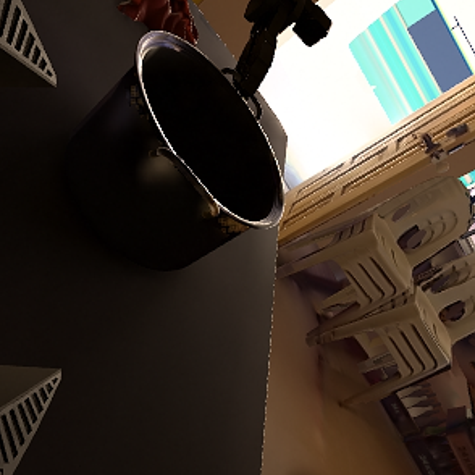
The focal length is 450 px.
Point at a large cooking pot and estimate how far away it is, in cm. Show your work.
Location: (155, 138)
Opposite edges: (129, 69), (213, 250)
Size in pixels = sqrt((213 - 129)**2 + (250 - 69)**2) = 200 px
Real size ~ 23.2 cm
Distance from the camera = focal length * real size / size in pixels = 450 * 23.2 / 200 = 52.2 cm
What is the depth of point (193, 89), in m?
0.662
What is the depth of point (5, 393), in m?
0.155
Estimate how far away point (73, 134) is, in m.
0.582
